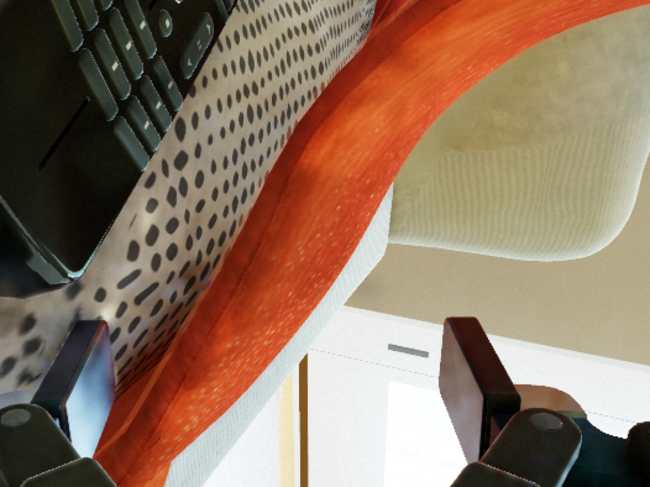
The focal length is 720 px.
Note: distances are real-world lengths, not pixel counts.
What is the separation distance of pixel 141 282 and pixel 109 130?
50mm

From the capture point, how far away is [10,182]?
0.113 metres

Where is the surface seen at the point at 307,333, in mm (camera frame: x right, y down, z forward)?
(-20, 96, 774)

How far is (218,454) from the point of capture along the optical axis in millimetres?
617

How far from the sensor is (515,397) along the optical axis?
0.136m

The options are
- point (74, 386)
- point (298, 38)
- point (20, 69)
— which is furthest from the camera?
point (298, 38)

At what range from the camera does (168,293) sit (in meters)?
0.192

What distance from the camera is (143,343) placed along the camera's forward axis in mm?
194

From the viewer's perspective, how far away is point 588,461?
0.125 metres

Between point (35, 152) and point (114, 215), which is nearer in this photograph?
point (35, 152)

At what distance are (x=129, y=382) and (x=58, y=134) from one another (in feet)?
0.356

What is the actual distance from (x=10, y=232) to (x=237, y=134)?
0.328 feet

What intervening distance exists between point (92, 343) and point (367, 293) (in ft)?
6.023

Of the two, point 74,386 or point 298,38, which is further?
point 298,38

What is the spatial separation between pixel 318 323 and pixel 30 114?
2.291ft

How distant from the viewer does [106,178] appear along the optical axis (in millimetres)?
138

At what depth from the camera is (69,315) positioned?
0.518ft

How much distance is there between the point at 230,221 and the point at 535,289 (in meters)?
1.677

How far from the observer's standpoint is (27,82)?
0.115 meters

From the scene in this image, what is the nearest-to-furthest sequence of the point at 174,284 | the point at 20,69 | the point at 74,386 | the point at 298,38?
the point at 20,69, the point at 74,386, the point at 174,284, the point at 298,38

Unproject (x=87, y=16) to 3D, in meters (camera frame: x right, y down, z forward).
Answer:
(-0.042, -0.040, 0.126)

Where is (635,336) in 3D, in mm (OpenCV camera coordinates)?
(726, 220, 1756)

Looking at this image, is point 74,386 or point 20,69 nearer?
point 20,69
